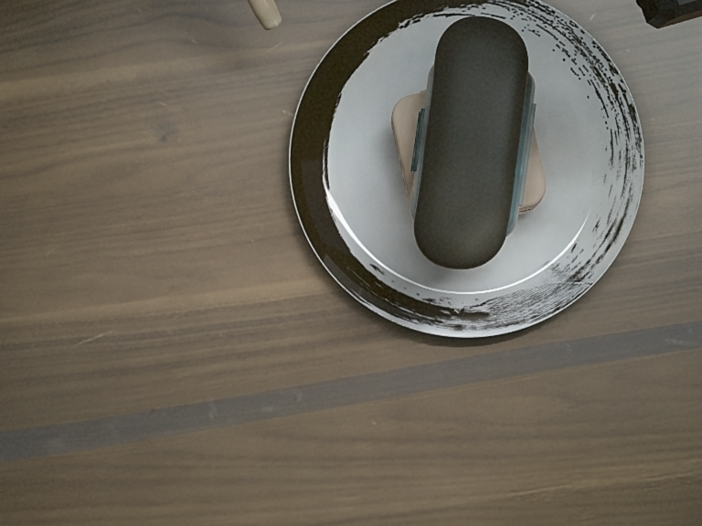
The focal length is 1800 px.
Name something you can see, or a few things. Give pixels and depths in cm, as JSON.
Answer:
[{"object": "dark glasses case", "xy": [481, 200], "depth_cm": 119.2}, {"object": "maraca", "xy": [261, 6], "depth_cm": 125.4}]

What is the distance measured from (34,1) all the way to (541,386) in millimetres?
473

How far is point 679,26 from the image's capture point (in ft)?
4.367

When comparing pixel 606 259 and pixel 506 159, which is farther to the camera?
pixel 606 259

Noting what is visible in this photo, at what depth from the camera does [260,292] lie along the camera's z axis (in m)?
1.325

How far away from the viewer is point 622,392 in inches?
51.68

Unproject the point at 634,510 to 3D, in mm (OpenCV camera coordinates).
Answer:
(206, 179, 1306)

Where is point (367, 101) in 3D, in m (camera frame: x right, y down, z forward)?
(0.012, -0.119, 1.330)

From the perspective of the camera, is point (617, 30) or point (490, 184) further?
point (617, 30)

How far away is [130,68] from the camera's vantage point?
134.0 cm

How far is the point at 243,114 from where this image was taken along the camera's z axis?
1335 millimetres

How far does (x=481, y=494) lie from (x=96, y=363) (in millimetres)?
298

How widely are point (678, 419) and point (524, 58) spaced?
299 mm

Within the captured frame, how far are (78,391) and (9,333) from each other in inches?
2.62

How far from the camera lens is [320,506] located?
1.312 m

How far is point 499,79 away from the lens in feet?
3.928

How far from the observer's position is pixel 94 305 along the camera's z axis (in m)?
1.327

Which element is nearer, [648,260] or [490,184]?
[490,184]
